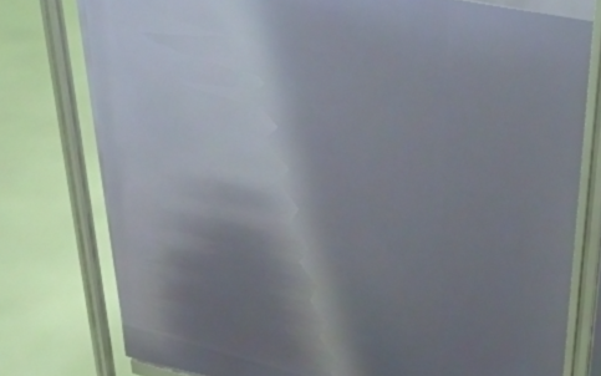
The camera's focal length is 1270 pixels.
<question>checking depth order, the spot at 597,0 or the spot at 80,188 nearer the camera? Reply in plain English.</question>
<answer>The spot at 597,0 is closer.</answer>
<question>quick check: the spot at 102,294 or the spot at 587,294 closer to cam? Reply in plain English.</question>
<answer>It looks like the spot at 587,294 is nearer.</answer>
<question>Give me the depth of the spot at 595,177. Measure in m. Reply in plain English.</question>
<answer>I'd say 2.0 meters.</answer>
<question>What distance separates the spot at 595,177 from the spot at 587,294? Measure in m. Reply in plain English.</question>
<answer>About 0.2 meters.</answer>
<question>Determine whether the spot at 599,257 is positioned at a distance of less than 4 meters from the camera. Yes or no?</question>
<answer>yes</answer>
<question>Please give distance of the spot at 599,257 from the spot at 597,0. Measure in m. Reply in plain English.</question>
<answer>Close to 0.5 meters.</answer>
